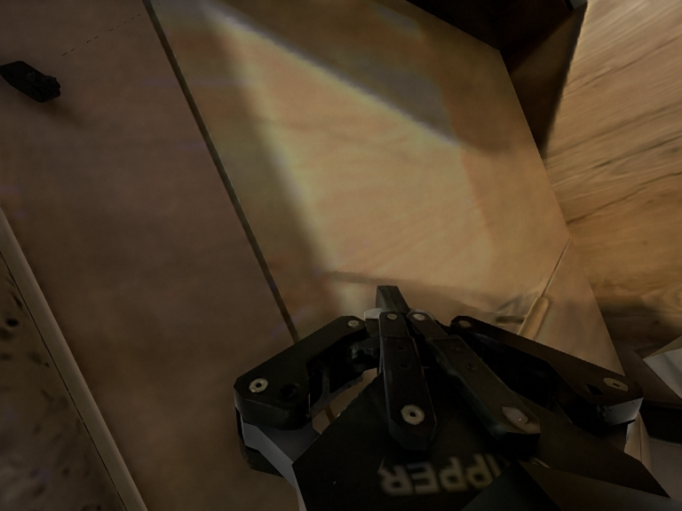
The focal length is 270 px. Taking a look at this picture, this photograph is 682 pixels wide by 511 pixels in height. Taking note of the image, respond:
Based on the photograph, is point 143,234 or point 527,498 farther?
point 143,234

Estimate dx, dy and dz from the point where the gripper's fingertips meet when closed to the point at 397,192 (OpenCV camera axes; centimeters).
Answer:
(1.7, -7.9, 4.6)

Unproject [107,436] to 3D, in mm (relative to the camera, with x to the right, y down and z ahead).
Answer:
(-79, 61, 91)

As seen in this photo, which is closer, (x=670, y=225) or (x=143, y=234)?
(x=143, y=234)

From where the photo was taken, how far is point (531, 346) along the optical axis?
0.102 m

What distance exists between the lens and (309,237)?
15.3cm

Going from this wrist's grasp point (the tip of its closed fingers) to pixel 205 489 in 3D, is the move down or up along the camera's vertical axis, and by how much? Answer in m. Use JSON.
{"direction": "down", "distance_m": 0.058}

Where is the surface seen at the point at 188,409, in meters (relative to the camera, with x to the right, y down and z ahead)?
(-0.057, 0.058, 0.102)

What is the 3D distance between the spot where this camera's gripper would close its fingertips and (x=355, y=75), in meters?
0.179

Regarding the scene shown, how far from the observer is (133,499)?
86mm

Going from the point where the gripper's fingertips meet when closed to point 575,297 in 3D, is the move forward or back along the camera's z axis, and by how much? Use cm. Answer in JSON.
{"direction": "forward", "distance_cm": 30.5}

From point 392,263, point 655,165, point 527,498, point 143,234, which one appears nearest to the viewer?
point 527,498

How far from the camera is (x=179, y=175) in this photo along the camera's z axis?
119mm

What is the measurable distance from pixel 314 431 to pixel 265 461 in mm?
20

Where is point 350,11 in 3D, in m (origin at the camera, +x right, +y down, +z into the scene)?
(0.008, -0.210, 0.234)

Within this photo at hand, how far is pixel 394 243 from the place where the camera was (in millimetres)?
199

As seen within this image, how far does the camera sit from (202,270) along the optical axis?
0.116 meters

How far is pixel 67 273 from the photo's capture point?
9.0cm

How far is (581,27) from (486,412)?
783mm

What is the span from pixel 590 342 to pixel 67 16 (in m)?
0.688

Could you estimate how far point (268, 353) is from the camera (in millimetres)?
125

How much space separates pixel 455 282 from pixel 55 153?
0.254 meters

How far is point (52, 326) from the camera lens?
0.290 ft

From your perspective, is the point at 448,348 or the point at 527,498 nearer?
the point at 527,498

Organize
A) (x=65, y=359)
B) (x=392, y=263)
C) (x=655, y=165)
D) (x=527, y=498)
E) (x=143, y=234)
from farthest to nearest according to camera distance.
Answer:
(x=655, y=165) → (x=392, y=263) → (x=143, y=234) → (x=65, y=359) → (x=527, y=498)

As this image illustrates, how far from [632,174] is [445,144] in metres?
0.529

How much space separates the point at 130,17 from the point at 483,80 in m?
0.476
